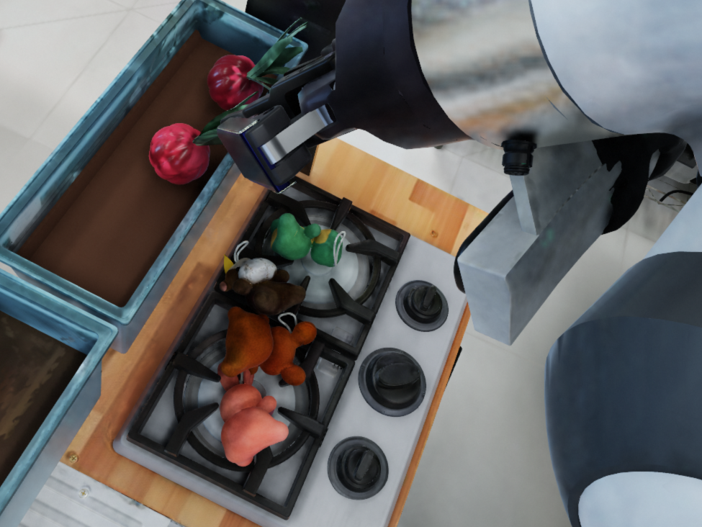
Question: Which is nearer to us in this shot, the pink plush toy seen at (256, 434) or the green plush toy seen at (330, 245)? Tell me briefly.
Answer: The pink plush toy is nearer the lens.

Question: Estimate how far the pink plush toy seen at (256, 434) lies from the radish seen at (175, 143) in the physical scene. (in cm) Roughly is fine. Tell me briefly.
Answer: They're about 21 cm apart.

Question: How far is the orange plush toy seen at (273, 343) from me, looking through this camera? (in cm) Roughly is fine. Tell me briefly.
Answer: Estimated at 52 cm.

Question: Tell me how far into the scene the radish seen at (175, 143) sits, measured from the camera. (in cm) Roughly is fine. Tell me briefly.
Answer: Close to 43 cm.

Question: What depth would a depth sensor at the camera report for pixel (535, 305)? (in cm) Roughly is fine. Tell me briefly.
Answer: 26 cm, roughly.

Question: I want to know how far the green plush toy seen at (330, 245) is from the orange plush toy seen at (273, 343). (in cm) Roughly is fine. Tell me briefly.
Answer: Close to 10 cm.

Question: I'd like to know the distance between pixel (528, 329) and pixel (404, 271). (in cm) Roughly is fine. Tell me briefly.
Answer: approx 77 cm

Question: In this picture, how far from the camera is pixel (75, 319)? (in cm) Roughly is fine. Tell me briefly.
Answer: Around 37 cm.

